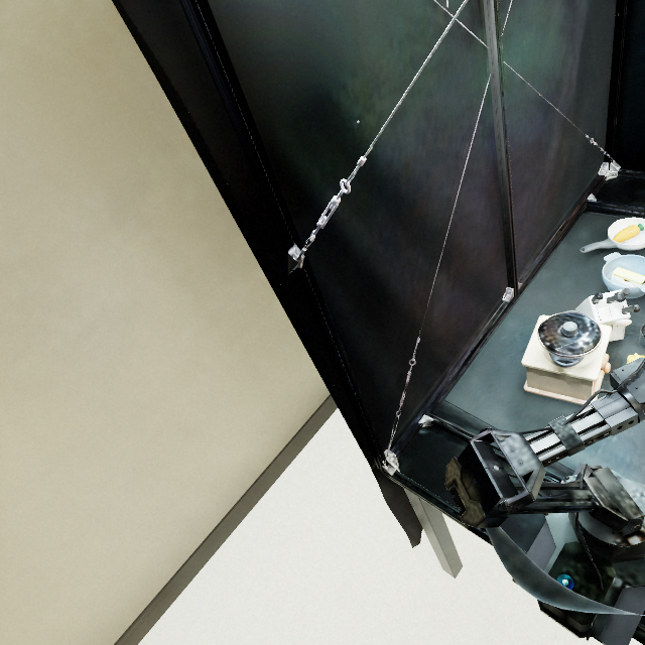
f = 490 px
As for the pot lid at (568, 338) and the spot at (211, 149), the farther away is the pot lid at (568, 338).
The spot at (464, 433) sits 1113 mm from the camera.
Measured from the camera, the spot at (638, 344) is 1136 mm away.
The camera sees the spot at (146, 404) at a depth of 1523 mm.
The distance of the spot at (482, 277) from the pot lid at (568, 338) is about 269 mm.
